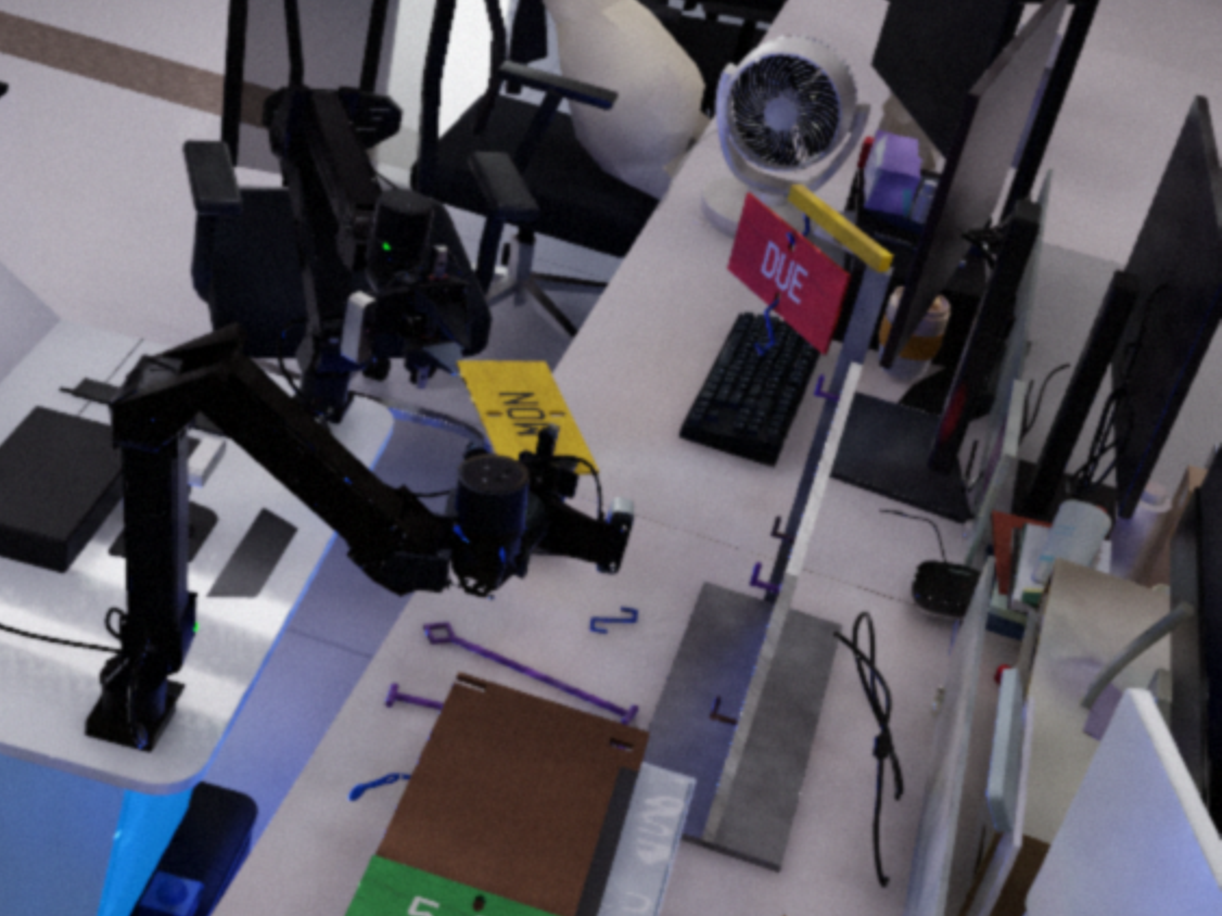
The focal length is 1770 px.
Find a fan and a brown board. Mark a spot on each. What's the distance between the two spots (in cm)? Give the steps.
Fan: at (793, 66), depth ~ 274.2 cm
Brown board: at (563, 784), depth ~ 157.7 cm
Offset in the image plane ~ 100.7 cm
Depth offset = 274.2 - 157.7 = 116.5 cm
Distance = sqrt(offset in the image plane**2 + depth offset**2) = sqrt(100.7**2 + 116.5**2) = 154.0 cm
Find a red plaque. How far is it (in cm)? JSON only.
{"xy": [754, 259], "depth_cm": 197.1}
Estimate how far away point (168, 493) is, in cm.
152.8
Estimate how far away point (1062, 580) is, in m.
1.95
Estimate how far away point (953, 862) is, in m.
1.75
